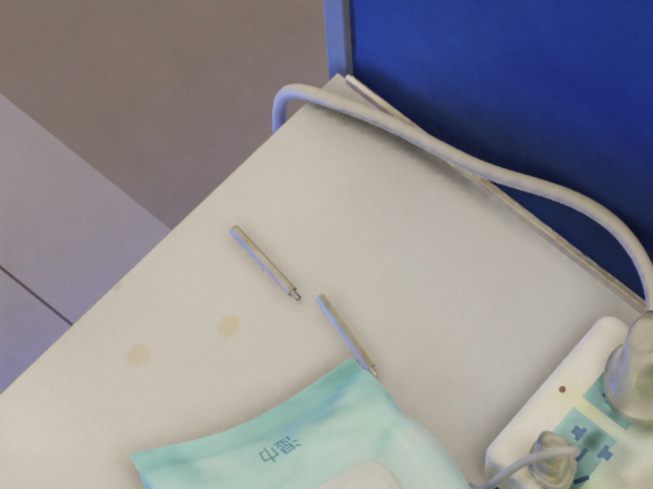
Prompt: If you measured straight from the hexagonal rod at <344, 329> to the point at <271, 446> with a ruler, what would you get?
Response: 84 mm

Prompt: What's the z-distance of the hexagonal rod at <344, 329> from the camera?
Response: 1001 mm

Prompt: How far back from the lens is the point at <177, 462>?
Response: 946 mm

Prompt: Is the separation between the point at <607, 443> and the camera under 1400 mm?
Response: yes

Prompt: Say whether the point at <544, 449> sits closer to the lens than the point at <314, 90> does.
Response: yes

Prompt: Checking: how far is the point at <322, 415> from my camera right now?
Response: 946 mm

Prompt: Give me the range from the camera to the point at <602, 328>.
Response: 967 mm

Prompt: In the actual world, the point at <322, 415> is how far from the point at <607, 443>?
Response: 128 mm

